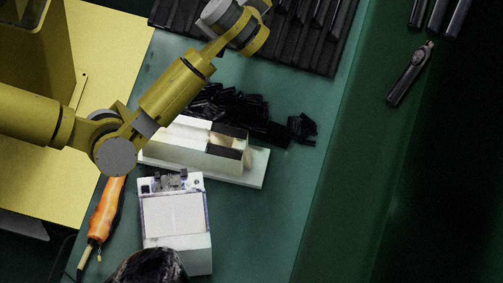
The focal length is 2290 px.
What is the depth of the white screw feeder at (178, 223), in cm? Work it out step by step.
Actual span ≈ 12.1 cm
Edge pixels: (141, 227), (208, 220)
Apparent span = √((208 − 141)² + (227 − 220)²) = 67 px
Distance from the camera = focal length × actual span ÷ apparent span = 2290 × 12.1 ÷ 67 = 413.6 cm
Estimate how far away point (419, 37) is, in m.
4.42
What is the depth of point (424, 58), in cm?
437.1
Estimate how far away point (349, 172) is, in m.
4.30
